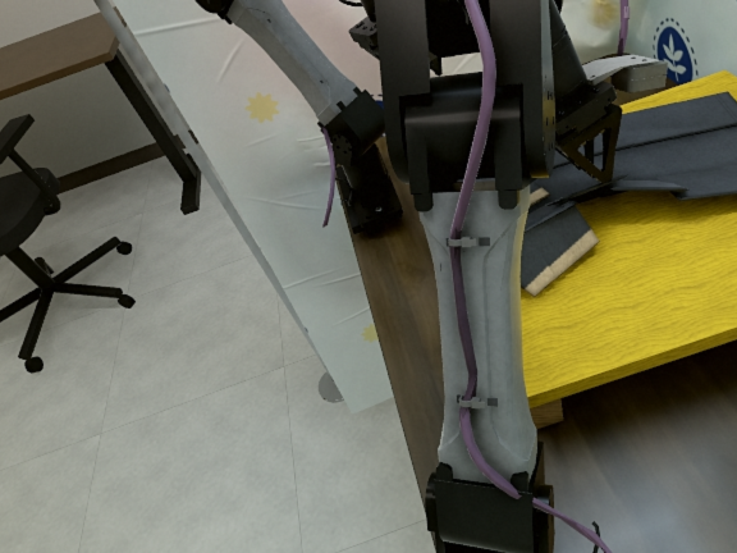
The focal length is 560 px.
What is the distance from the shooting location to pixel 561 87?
514mm

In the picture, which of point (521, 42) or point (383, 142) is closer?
point (521, 42)

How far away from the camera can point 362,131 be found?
2.615 feet

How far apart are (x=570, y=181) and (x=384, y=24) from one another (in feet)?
1.41

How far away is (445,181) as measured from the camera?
0.35 meters

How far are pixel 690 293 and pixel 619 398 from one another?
0.434ft

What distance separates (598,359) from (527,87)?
0.987ft

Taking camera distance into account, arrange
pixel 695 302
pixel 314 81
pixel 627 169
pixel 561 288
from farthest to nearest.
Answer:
pixel 314 81
pixel 627 169
pixel 561 288
pixel 695 302

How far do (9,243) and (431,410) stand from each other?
1729 mm

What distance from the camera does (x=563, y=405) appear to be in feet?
1.90

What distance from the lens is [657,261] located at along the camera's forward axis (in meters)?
0.55

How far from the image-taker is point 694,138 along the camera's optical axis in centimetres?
65.0

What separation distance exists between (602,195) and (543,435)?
0.936ft

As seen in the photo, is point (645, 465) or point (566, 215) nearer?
point (645, 465)

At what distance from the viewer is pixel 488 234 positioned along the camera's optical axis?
319mm

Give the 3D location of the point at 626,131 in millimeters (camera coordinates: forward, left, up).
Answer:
(692, -333, 188)

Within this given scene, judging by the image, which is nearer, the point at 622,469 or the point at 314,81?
the point at 622,469

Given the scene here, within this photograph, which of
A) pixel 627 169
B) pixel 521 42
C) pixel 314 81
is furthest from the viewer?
pixel 314 81

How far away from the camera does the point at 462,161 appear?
316mm

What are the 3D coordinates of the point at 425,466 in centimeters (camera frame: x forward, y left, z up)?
(58.3, -6.1, -20.0)

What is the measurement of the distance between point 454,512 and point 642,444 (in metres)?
0.26

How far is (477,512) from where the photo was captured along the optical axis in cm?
36.8

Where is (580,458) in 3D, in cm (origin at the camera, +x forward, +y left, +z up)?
(53.6, -21.1, -18.1)
